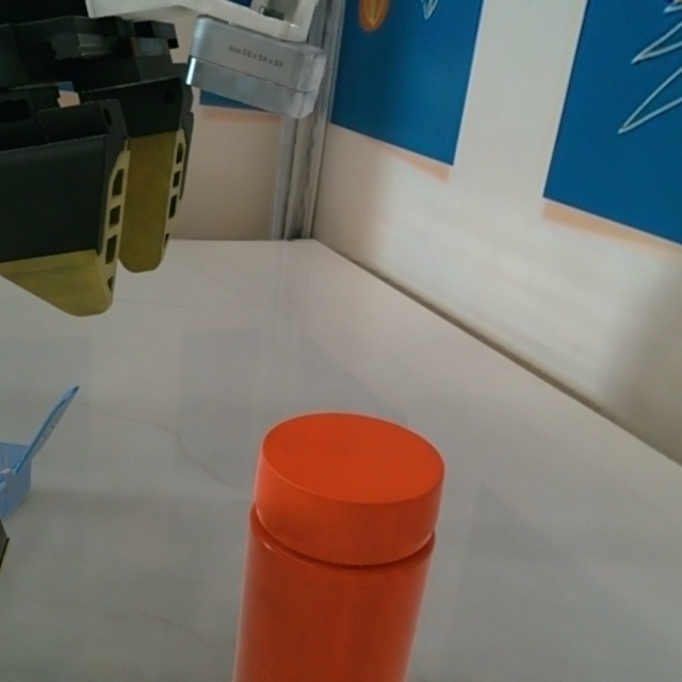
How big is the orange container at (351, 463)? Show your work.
True size ≈ 4.9 cm
Opposite edges: (256, 475), (441, 502)
Apparent size = √((441 - 256)² + (502 - 475)²) = 187 px
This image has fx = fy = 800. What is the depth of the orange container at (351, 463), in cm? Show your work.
Depth = focal length · true size / apparent size = 800 · 4.9 / 187 = 21.0 cm
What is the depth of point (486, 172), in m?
0.687
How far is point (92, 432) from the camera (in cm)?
43.6
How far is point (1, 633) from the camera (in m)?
0.289
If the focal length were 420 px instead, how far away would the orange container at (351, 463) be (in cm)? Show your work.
Depth = focal length · true size / apparent size = 420 · 4.9 / 187 = 11.0 cm
